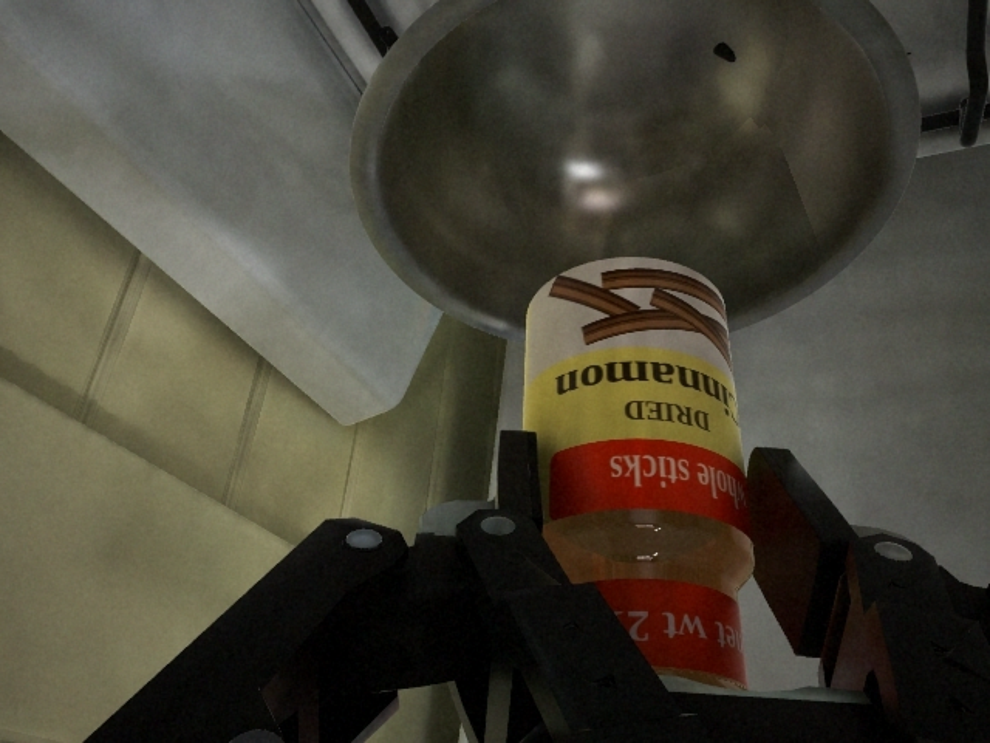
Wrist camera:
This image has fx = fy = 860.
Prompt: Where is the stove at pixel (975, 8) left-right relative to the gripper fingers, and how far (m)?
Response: Right: 0.143 m

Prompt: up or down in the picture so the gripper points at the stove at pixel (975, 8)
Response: Up

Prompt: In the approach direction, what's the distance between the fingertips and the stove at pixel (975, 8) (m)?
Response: About 0.176 m

